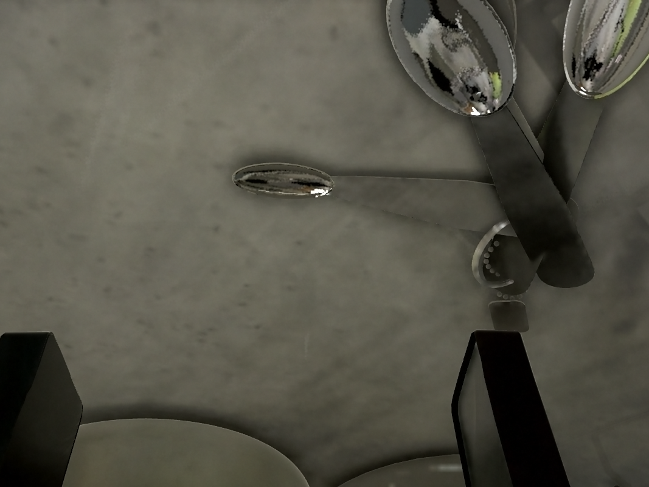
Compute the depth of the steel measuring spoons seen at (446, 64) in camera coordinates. 0.16 meters.
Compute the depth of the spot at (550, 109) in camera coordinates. 0.18 meters.
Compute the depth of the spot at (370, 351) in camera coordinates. 0.26 meters.
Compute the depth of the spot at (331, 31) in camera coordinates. 0.16 meters.
